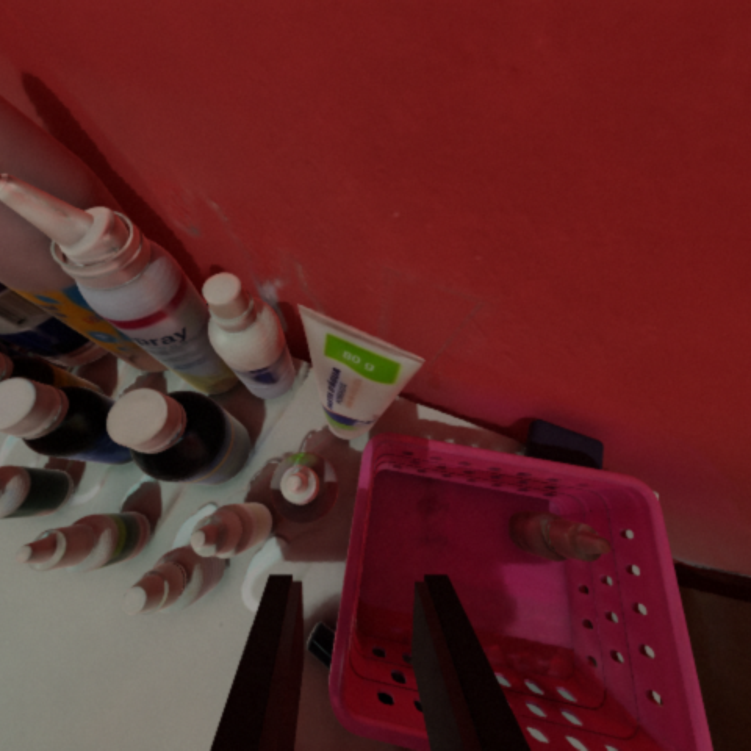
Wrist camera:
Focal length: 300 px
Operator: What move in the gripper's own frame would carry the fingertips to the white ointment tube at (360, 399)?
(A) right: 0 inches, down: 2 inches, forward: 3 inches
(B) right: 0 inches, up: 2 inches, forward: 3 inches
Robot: (B) right: 0 inches, up: 2 inches, forward: 3 inches
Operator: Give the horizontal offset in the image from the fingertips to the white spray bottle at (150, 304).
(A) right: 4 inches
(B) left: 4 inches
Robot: (B) left: 4 inches
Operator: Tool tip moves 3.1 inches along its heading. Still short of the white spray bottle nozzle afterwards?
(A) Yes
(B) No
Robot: (B) No
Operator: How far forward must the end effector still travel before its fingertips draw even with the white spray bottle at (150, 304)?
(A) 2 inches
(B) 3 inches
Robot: (B) 3 inches
